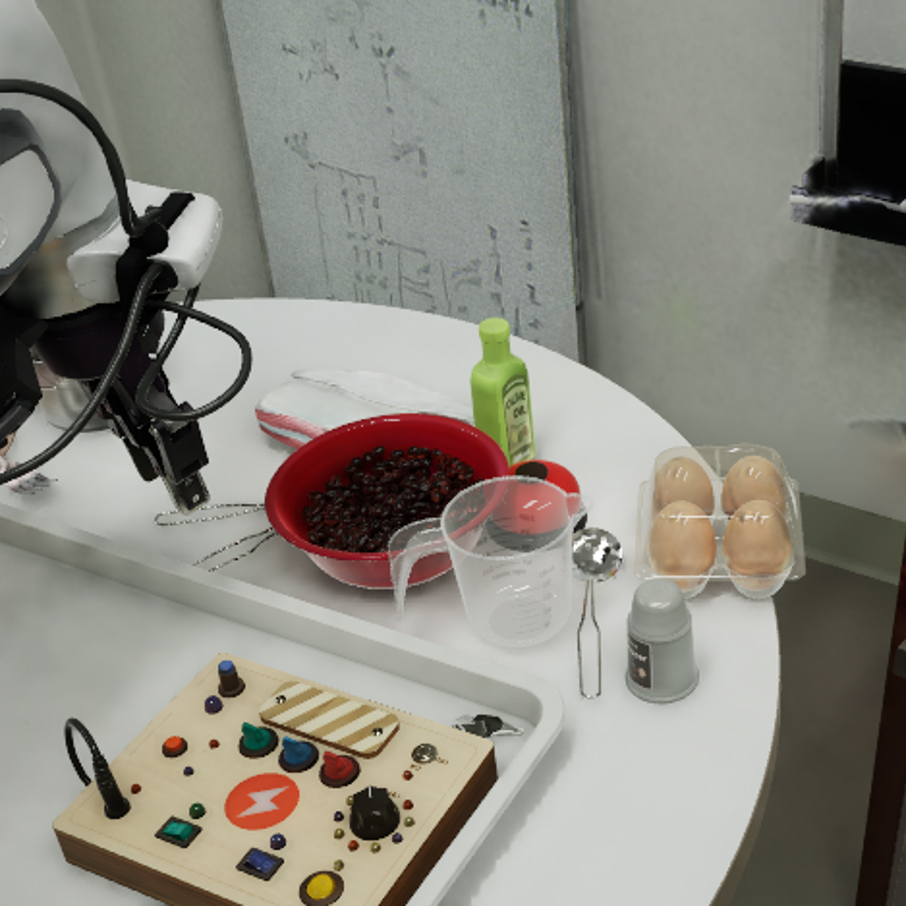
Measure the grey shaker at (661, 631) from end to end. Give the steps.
Actual size ≈ 7.7 cm
Edge pixels: (661, 580), (661, 703)
Size in the image = 703 − 580 = 123 px
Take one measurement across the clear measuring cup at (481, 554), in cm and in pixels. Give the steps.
Actual size ≈ 11.3 cm
Edge pixels: (392, 535), (571, 573)
Size in the image = √((571 − 392)² + (573 − 535)²) = 183 px
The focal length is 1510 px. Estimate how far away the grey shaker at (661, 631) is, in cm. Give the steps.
Distance from the camera = focal length × actual size ÷ size in the image = 1510 × 7.7 ÷ 123 = 94.5 cm
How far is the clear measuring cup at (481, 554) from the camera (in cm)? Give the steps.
Distance from the camera = focal length × actual size ÷ size in the image = 1510 × 11.3 ÷ 183 = 93.2 cm
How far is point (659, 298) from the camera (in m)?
2.050
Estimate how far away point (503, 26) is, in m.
1.919
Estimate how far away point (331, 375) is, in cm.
118.5
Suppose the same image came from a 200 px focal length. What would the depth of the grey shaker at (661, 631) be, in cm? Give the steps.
Distance from the camera = focal length × actual size ÷ size in the image = 200 × 7.7 ÷ 123 = 12.5 cm
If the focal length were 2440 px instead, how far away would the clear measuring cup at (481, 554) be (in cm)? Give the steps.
Distance from the camera = focal length × actual size ÷ size in the image = 2440 × 11.3 ÷ 183 = 150.7 cm
